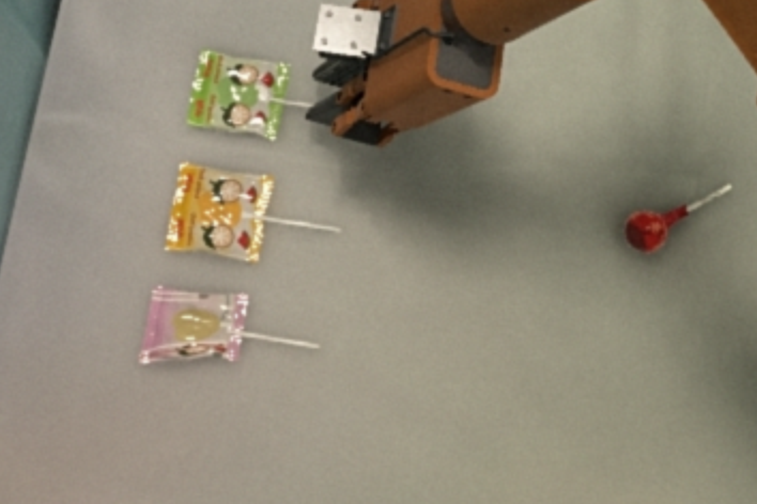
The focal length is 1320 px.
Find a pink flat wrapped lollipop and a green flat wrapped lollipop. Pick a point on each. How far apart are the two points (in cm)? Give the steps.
Pink flat wrapped lollipop: at (195, 317), depth: about 82.4 cm
Green flat wrapped lollipop: at (238, 88), depth: about 86.7 cm
Difference in the image plane: about 14.5 cm
Depth difference = 86.7 - 82.4 = 4.3 cm
Straight-line distance = sqrt(difference in the image plane^2 + depth difference^2) = sqrt(14.5^2 + 4.3^2) = 15.1 cm
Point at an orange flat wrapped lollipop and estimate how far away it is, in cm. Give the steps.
Location: (199, 223)
Edge pixels: (173, 205), (339, 230)
Size in pixels = sqrt((339 - 173)^2 + (230 - 205)^2) = 168 px
True size: about 10.9 cm
Depth = focal length * true size / size in pixels = 1320 * 10.9 / 168 = 85.6 cm
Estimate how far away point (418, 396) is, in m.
0.811
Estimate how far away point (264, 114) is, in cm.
86.4
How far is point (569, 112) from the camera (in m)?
0.863
